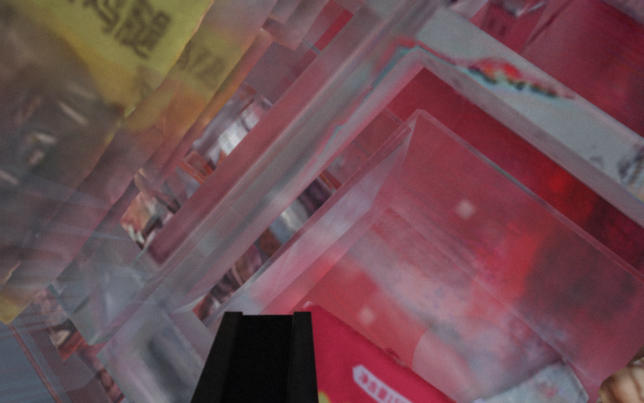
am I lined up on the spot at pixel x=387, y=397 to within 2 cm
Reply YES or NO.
NO.
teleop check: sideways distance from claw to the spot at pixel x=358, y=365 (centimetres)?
right: 2.7
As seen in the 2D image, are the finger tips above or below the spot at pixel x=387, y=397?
Above.
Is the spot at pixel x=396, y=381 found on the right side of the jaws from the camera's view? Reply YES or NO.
YES.
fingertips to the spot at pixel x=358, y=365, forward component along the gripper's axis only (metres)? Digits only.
0.018
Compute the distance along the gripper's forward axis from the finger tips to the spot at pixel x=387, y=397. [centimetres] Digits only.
0.9
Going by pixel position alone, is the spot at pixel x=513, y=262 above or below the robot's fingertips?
Above.
